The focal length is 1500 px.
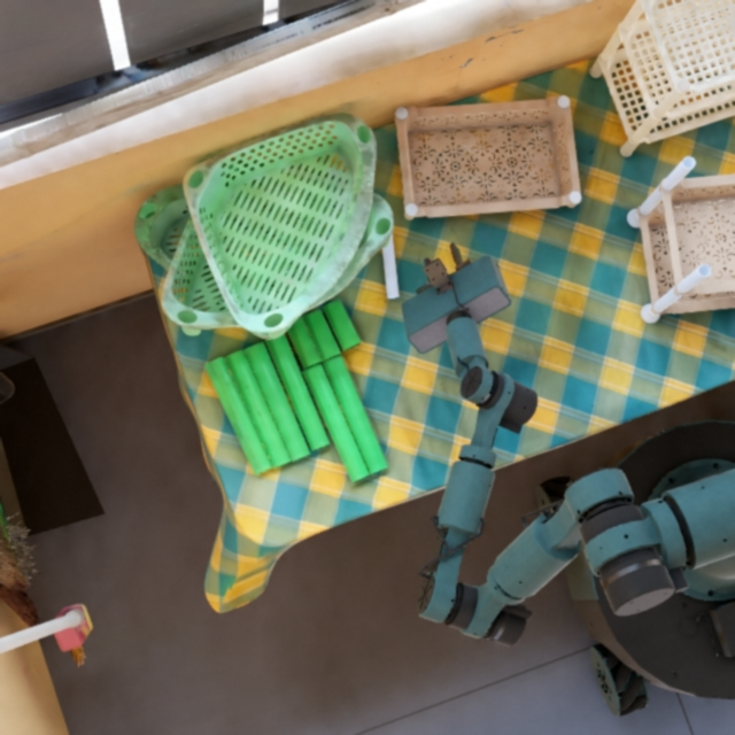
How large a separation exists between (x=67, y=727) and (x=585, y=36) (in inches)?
61.54

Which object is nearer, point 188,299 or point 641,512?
point 641,512

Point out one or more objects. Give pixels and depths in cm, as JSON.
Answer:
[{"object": "pink brush", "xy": [64, 631], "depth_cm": 237.1}, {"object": "green corner basket", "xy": [356, 215], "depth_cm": 216.9}]

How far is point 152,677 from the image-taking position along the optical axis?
2.829 m

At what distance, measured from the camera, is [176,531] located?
2.874 metres

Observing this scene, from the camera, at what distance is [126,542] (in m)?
2.864

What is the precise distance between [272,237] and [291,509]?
41.9 cm

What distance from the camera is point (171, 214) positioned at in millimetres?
2282

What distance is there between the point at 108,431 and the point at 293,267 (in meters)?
0.853

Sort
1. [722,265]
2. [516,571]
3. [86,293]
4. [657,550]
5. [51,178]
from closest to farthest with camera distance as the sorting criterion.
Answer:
[657,550], [516,571], [51,178], [722,265], [86,293]

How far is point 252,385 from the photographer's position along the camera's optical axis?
225.9 cm

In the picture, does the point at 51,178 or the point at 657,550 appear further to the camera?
the point at 51,178

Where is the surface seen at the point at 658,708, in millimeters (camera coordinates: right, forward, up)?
(559, 2888, -654)

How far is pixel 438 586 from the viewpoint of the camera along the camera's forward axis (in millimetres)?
1956

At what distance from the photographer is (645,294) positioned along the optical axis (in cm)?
234.3

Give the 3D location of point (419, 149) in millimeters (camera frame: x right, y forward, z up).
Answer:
(82, 2351, 340)

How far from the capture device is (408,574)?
2.892 m

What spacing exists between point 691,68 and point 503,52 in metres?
0.285
